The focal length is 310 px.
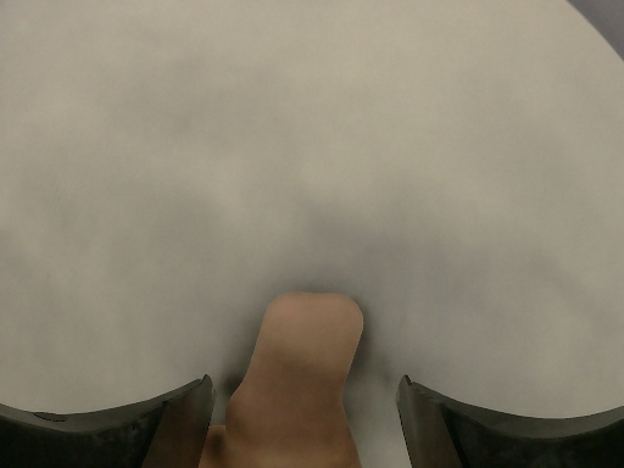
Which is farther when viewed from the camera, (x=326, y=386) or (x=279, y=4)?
(x=279, y=4)

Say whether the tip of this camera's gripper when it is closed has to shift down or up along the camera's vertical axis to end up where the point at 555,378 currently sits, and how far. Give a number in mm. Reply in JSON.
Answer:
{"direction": "down", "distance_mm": 28}

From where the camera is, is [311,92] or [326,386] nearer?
[326,386]

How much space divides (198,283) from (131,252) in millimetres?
36

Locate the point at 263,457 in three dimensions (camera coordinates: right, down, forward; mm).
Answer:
(-17, 81, 90)

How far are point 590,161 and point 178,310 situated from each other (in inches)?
9.36

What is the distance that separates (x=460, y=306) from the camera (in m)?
0.125

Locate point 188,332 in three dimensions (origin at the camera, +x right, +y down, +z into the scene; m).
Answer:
(-0.054, 0.043, 0.123)

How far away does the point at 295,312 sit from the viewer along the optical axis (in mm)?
99

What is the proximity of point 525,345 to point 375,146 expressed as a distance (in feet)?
0.414

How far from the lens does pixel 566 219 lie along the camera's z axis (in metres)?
0.126

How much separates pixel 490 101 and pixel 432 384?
14.0 cm

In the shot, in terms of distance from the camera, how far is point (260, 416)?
0.303 ft

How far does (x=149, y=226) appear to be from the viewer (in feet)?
0.405

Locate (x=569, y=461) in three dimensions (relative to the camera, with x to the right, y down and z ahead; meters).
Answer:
(0.040, 0.035, 0.026)

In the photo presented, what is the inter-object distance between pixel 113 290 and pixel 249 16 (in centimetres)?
14.9

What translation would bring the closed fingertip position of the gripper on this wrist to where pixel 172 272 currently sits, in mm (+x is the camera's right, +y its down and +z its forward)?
(-58, -39, 15)

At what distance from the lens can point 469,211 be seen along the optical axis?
125mm

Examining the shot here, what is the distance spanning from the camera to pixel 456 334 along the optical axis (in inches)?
4.90

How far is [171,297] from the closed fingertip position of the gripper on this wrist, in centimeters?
6.7

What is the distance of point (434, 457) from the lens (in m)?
0.070

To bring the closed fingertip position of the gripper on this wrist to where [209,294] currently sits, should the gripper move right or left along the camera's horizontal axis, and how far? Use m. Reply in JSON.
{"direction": "left", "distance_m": 0.041}

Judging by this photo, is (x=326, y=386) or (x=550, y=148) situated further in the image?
(x=550, y=148)

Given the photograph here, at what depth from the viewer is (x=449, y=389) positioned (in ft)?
0.407

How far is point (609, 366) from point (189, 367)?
262 millimetres
